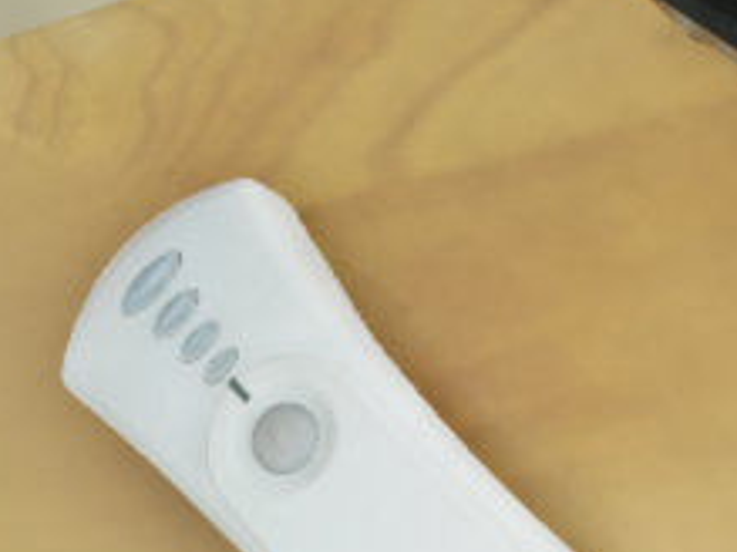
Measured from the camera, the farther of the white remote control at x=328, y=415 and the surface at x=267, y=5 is the surface at x=267, y=5.
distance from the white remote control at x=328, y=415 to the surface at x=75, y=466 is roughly 90 mm
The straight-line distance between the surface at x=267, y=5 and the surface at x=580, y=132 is 90 mm.
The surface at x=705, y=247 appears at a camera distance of 387 mm.
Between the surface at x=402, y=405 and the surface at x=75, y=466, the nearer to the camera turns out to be the surface at x=402, y=405.
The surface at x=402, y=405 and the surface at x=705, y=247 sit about 71 mm from each other.
